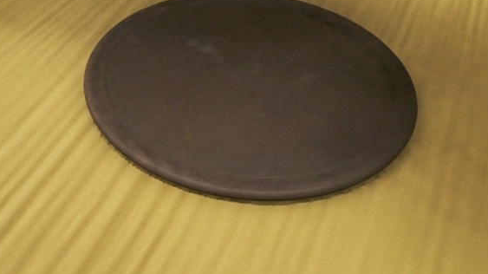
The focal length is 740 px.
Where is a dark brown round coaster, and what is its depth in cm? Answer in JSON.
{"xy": [165, 98], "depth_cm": 21.6}
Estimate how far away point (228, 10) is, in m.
0.257
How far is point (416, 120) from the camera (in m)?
0.210
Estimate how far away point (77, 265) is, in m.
0.170
